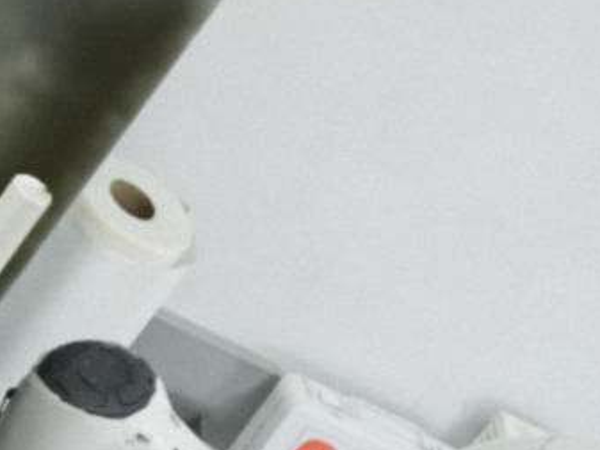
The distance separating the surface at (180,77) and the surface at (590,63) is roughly one foot.
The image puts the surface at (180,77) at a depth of seven feet.
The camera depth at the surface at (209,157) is seven feet.
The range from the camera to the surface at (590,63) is seven feet.
